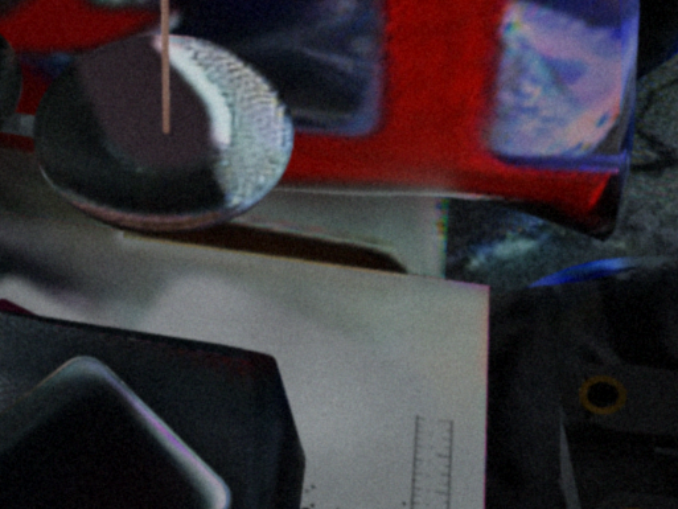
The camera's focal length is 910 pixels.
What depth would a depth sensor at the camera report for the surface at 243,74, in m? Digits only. 0.484
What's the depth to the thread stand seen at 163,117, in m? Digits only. 0.447
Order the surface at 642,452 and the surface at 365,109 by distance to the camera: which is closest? surface at 642,452
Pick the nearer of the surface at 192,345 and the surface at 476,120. surface at 192,345
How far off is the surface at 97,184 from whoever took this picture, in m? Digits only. 0.429
